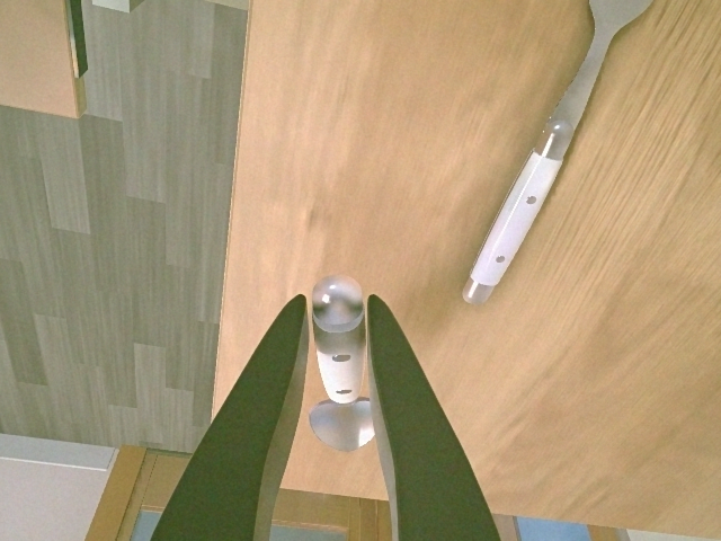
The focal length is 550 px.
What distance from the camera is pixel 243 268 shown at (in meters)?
0.27

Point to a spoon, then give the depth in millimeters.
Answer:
[340, 328], 140 millimeters

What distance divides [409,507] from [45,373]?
1.92 m

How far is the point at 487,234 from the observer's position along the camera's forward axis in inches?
9.90

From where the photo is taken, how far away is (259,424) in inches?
4.51

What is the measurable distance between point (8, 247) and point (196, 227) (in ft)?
1.64

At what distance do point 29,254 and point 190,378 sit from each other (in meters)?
0.59

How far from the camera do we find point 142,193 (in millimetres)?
1300

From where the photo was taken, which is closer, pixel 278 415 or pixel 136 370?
pixel 278 415

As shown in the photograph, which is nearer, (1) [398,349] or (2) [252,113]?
(1) [398,349]

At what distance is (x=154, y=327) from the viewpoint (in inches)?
62.43

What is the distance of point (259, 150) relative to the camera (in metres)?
0.23

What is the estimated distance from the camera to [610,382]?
12.84 inches

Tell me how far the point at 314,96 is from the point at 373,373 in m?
0.13

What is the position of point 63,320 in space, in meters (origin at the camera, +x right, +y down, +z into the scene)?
(-0.852, 0.144, 1.570)

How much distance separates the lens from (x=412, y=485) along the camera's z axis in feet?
0.34

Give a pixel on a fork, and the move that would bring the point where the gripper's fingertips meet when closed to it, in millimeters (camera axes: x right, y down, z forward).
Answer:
[623,12], offset (99, -104, 37)

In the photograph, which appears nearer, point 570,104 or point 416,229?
point 570,104

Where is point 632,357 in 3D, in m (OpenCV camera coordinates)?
(0.155, 0.050, 0.312)
